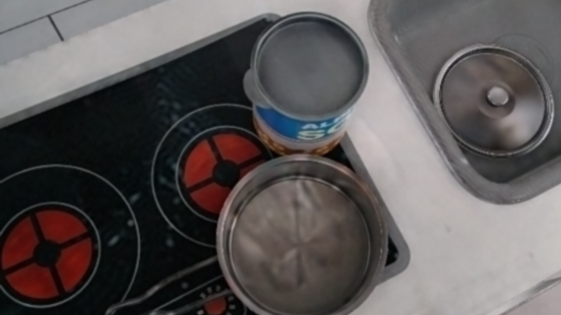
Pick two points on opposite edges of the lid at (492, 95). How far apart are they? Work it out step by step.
Physical size ~ 9.5 cm
Edges: (464, 48), (527, 153)
Apparent size = sqrt((527 - 464)**2 + (153 - 48)**2) = 122 px
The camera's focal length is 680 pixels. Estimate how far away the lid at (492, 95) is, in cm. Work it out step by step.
Depth = focal length * physical size / apparent size = 680 * 9.5 / 122 = 53.0 cm
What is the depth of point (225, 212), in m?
0.39
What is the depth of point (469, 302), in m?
0.42
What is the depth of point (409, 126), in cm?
45.3
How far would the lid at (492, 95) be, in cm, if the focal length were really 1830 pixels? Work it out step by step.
Depth = focal length * physical size / apparent size = 1830 * 9.5 / 122 = 142.5 cm
